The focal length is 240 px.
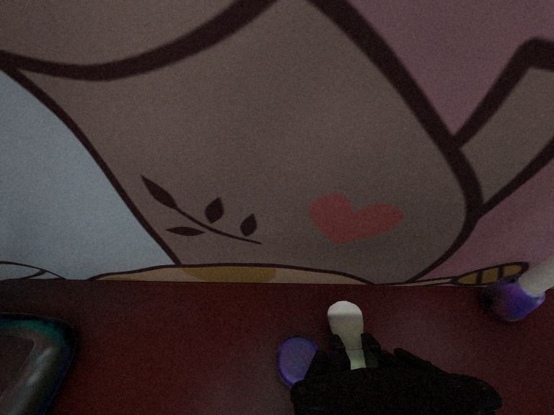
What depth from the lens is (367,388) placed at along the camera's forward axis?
0.10 meters

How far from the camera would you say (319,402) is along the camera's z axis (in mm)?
98

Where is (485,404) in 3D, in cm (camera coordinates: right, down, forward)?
(8.3, 7.9, 9.4)

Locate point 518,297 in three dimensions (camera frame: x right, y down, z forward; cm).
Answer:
(19.7, 7.4, 19.2)

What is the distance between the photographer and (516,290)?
193 millimetres

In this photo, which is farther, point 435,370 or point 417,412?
point 435,370

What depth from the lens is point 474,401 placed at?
9.5 cm

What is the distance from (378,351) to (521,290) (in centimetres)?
14.1

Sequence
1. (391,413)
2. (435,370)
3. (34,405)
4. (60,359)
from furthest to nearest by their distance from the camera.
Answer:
(60,359)
(34,405)
(435,370)
(391,413)

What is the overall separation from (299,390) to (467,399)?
0.225 feet

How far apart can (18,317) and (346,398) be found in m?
0.28

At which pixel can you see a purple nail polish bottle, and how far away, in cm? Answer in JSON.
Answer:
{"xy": [513, 302], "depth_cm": 19.6}

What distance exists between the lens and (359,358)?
16.1cm

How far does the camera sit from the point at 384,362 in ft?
0.46

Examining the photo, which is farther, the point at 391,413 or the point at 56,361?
the point at 56,361

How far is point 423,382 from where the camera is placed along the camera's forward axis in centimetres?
10.8

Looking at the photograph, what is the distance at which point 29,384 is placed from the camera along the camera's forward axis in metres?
0.17
